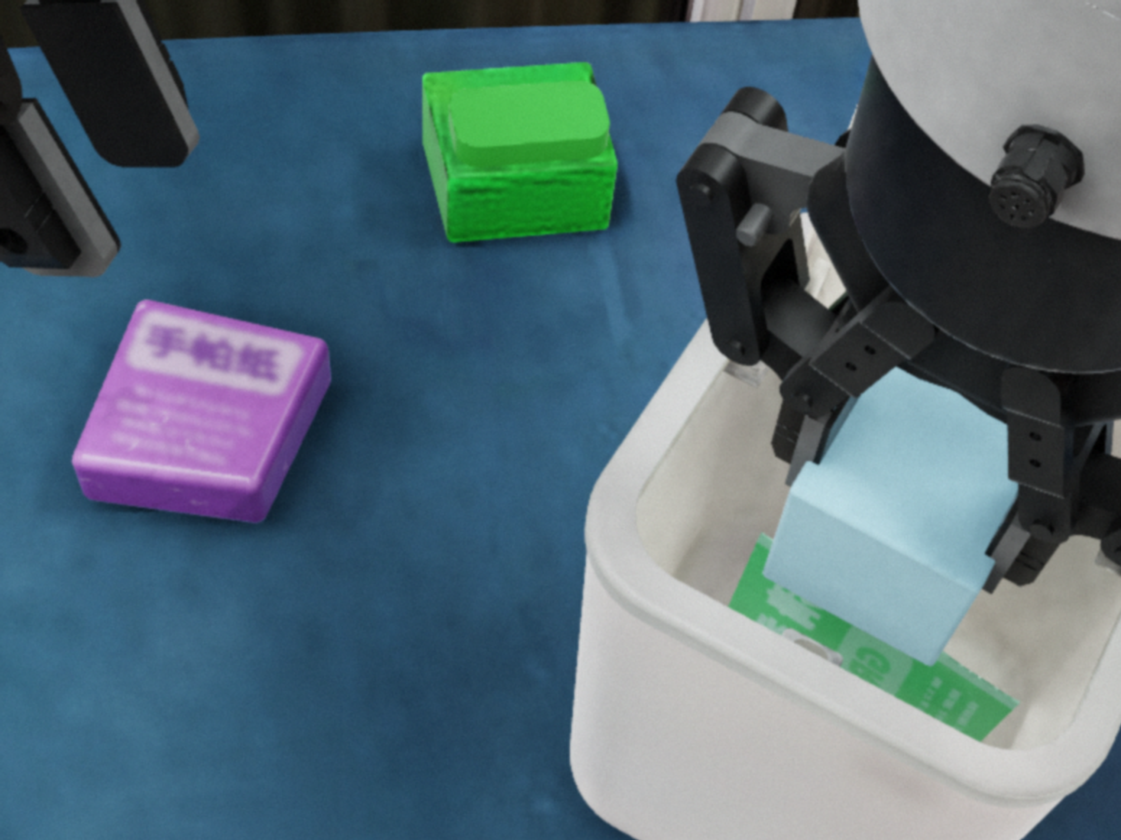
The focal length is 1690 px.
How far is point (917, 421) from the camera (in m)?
0.405
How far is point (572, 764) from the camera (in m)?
0.537
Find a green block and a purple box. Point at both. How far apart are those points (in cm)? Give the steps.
Green block: pixel (556, 138), depth: about 61.4 cm
Purple box: pixel (232, 434), depth: about 56.2 cm
Offset in the image plane: about 15.1 cm
Depth offset = 61.4 - 56.2 = 5.2 cm
Distance = sqrt(offset in the image plane^2 + depth offset^2) = sqrt(15.1^2 + 5.2^2) = 16.0 cm
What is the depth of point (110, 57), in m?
0.338
